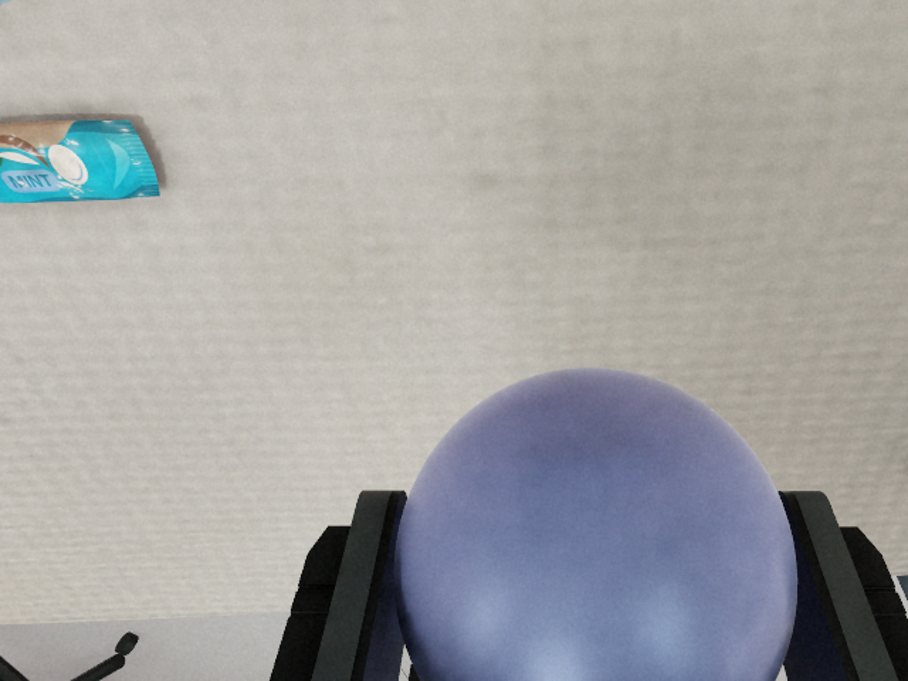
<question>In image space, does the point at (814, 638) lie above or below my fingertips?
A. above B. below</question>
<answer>B</answer>
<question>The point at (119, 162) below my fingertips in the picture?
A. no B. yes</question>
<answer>A</answer>
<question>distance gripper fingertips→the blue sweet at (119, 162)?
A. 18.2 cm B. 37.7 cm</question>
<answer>A</answer>
